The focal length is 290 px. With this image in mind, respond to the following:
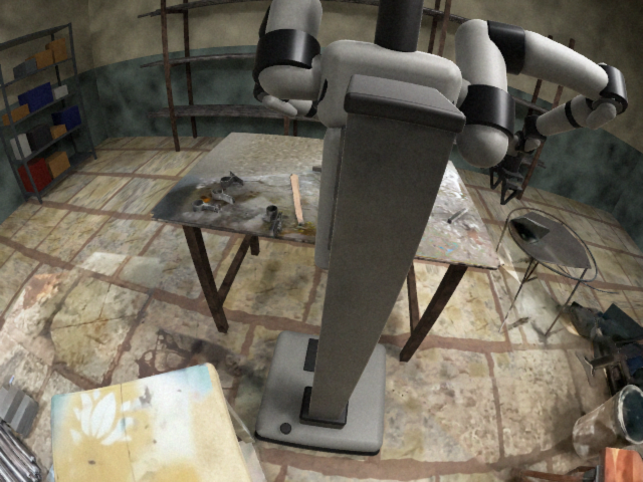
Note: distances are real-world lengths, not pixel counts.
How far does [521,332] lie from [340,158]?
1.740 meters

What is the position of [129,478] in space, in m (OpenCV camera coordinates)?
(-0.338, 0.417, 0.307)

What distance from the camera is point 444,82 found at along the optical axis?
12.48 inches

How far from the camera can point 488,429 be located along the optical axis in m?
1.016

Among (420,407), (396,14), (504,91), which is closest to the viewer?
(396,14)

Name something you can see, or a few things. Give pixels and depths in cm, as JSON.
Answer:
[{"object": "dark faceted panel", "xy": [529, 230], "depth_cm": 120.2}, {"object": "round metal-rimmed stand", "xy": [556, 250], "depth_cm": 118.0}, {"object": "grey blocks", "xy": [34, 402], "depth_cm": 79.1}]

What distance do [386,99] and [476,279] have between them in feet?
6.158

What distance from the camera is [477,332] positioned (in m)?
1.446

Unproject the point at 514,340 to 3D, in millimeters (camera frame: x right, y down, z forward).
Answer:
(1152, 596, 1395)

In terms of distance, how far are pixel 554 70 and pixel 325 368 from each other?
27.13 inches

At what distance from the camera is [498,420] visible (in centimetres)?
104.5

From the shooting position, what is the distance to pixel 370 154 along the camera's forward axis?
0.845 ft

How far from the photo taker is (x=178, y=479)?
0.332m

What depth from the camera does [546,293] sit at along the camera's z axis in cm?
168.2

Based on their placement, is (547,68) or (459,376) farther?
(459,376)

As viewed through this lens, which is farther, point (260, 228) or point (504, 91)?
point (260, 228)

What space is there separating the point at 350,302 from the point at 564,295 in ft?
7.391

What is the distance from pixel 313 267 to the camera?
1.762m
